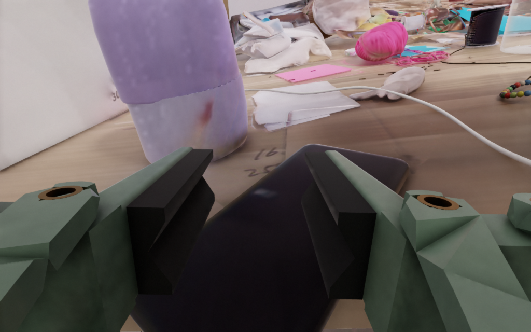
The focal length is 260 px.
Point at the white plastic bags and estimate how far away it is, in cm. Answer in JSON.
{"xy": [272, 45], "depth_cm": 59.1}
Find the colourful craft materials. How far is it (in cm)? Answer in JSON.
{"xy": [444, 14], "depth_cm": 71.8}
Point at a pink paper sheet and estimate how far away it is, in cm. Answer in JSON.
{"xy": [307, 72], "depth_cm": 51.1}
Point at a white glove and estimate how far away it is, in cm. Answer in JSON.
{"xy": [405, 77], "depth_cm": 31.6}
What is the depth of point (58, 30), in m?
0.345
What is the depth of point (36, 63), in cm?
31.9
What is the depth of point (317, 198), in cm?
8.9
